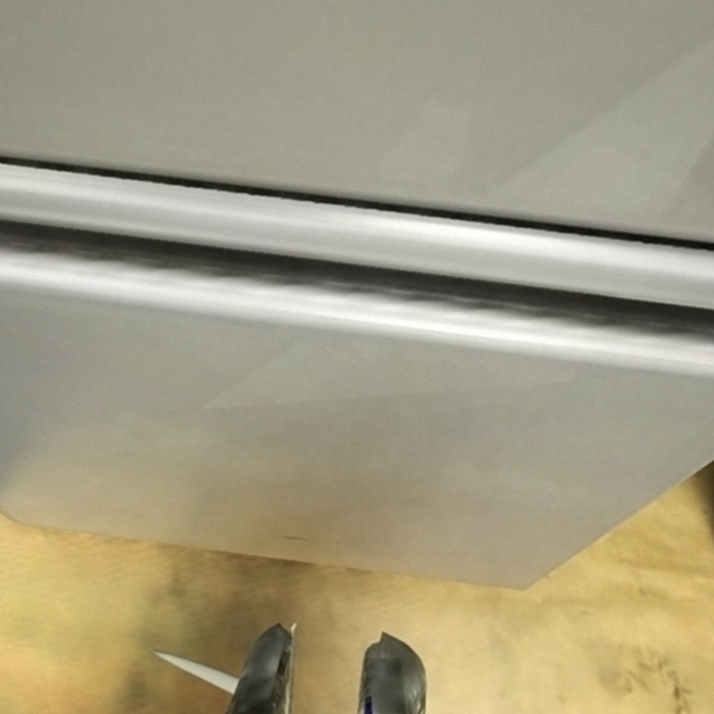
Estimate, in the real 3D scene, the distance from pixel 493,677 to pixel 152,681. roughly 9.6 inches
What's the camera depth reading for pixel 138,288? roughly 5.2 inches
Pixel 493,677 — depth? roughly 13.4 inches
